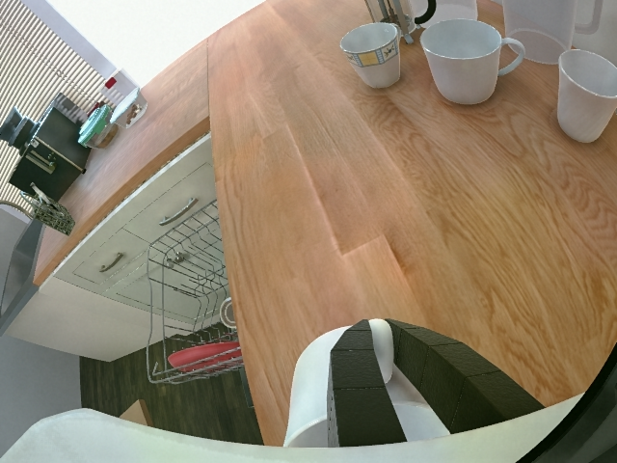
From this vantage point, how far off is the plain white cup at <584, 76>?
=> 20.9 cm
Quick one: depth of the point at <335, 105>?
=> 42.8 cm
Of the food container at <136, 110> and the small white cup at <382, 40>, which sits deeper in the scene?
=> the food container
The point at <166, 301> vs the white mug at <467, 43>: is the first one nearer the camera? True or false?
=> false
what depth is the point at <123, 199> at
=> 69.1 cm
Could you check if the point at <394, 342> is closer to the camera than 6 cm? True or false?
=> false
